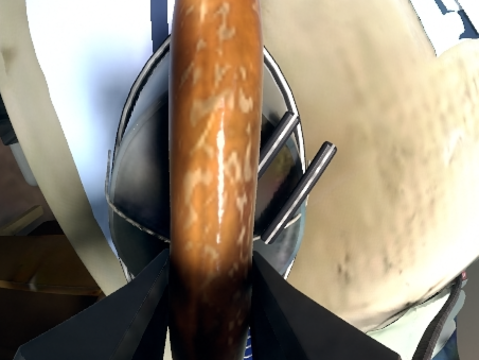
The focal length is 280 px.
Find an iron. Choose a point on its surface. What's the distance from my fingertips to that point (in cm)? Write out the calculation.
Where the fingertips would meet: pixel (210, 261), depth ≈ 11.2 cm
Iron: pixel (198, 180), depth ≈ 8.3 cm
Forward = object depth − fingertip depth = 8.3 − 11.2 = -2.9 cm
Right of the fingertips ≈ -0.4 cm
Down from the fingertips ≈ -3.5 cm
Distance = √(forward² + right² + down²) = √((-2.9)² + (-0.4)² + (-3.5)²) = 4.6 cm
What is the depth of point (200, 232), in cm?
8.5
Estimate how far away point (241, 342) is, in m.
0.092
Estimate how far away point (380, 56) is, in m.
0.181
